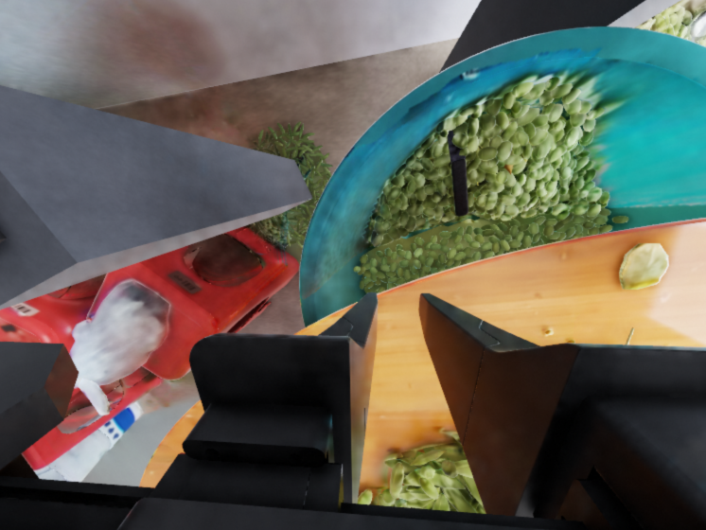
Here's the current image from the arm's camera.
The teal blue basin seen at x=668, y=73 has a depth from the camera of 0.160 meters.
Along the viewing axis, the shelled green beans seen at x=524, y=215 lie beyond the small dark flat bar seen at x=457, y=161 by 0.041 meters.
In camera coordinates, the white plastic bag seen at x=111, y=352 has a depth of 0.466 meters.
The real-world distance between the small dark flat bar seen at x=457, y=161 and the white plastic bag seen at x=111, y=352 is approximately 0.702 meters.
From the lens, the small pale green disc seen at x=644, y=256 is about 0.134 meters away.
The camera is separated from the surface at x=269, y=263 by 0.833 meters.
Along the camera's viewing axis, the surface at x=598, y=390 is 0.038 meters out.
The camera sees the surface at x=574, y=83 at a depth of 0.180 meters.
